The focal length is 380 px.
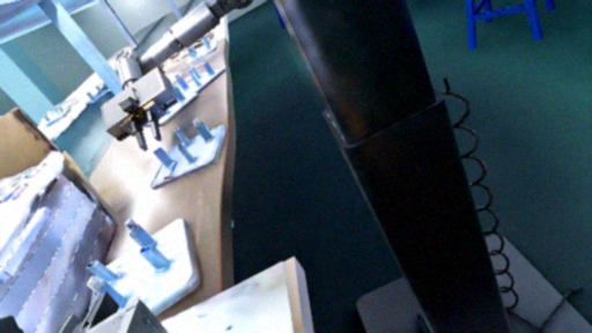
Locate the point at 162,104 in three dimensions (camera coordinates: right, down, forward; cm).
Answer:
(-27.5, -12.7, 78.3)

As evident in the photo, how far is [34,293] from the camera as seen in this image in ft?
1.49

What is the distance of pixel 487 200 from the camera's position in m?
1.30

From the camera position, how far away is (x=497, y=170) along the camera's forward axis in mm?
1377

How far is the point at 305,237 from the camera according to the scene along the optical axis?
5.142 ft

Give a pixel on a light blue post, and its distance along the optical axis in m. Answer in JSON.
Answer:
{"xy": [91, 58], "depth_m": 1.383}

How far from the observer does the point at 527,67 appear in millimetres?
1771

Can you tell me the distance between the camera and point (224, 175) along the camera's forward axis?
0.66 metres

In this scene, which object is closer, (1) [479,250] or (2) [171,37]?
(1) [479,250]

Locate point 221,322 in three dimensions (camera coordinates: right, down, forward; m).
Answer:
(-0.069, 0.144, 0.353)

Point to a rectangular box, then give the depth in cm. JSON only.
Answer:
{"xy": [297, 279], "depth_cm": 35.6}

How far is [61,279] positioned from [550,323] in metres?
1.01

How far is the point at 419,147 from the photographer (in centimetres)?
55.7

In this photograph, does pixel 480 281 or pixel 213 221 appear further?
pixel 480 281

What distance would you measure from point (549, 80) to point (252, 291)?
1.77 metres

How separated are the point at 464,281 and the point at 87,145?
49.45 inches

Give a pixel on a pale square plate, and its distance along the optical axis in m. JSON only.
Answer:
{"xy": [193, 155], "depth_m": 0.746}

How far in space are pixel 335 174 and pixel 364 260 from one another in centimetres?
56.5

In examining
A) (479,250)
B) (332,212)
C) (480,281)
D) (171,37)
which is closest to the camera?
(479,250)

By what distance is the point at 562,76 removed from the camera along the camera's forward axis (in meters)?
1.61

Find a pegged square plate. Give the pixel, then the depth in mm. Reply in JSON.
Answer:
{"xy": [209, 75], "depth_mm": 1194}
